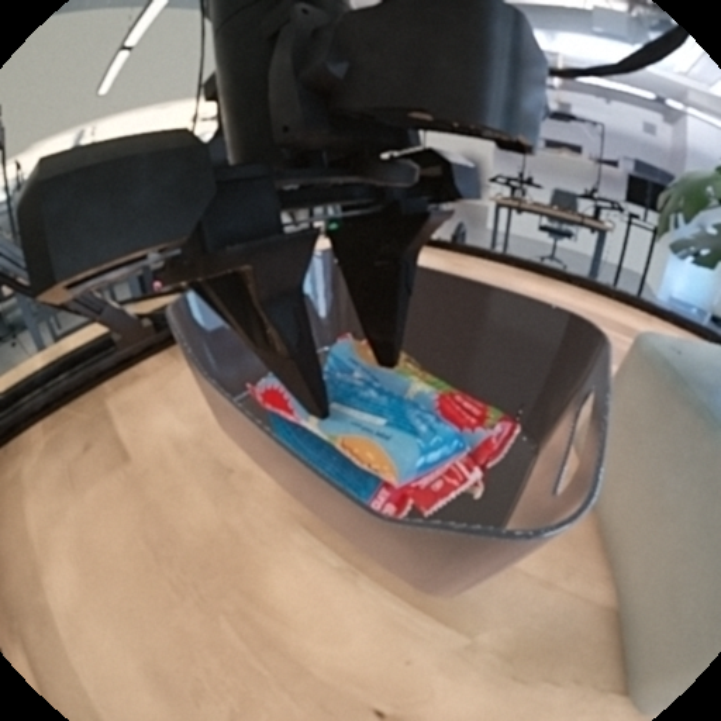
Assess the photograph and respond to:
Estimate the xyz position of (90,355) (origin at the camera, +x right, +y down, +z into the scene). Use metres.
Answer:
(-0.279, -0.005, 0.248)

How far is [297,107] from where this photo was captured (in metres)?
0.060

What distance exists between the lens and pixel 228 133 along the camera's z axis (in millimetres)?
81

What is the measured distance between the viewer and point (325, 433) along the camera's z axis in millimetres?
133

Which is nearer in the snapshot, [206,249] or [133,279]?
[206,249]

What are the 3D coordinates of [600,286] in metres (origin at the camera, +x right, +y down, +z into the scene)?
(0.386, -0.119, 0.403)

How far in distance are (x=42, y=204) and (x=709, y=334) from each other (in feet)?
2.176

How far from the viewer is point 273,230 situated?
0.241 feet

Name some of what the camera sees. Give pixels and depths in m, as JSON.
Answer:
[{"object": "green potted plant", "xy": [687, 207], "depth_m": 0.061}, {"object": "blue granola bar", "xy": [403, 445], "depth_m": 0.103}]

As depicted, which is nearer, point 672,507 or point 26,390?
point 672,507

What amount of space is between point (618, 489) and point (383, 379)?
0.462ft

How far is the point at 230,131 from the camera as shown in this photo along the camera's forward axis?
0.261ft

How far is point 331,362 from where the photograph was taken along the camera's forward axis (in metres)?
0.188

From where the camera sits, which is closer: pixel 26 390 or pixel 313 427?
pixel 313 427

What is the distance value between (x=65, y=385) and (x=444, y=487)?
0.970 feet

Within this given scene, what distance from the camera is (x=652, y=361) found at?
108mm

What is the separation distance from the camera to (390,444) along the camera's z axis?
106mm

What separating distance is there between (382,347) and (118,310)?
0.228 meters
